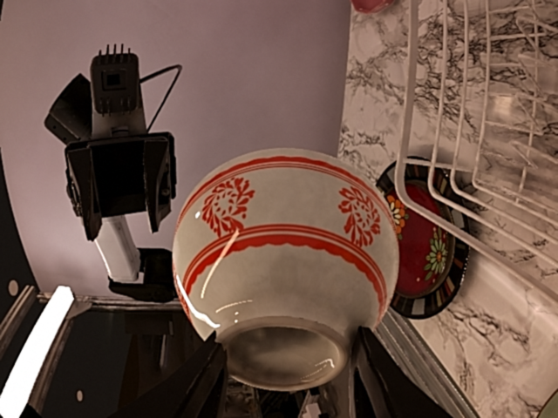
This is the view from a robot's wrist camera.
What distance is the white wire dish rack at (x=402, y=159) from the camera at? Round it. 23 centimetres.
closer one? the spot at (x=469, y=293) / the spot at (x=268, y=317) The spot at (x=268, y=317).
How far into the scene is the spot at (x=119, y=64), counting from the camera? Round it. 15 centimetres.
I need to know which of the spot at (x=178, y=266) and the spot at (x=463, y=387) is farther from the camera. The spot at (x=463, y=387).
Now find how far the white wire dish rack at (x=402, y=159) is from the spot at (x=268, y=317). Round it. 21 centimetres.
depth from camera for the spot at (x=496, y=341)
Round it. 21 centimetres.
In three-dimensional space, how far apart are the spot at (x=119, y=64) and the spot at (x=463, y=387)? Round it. 48 centimetres.
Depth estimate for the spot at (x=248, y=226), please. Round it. 9 centimetres.
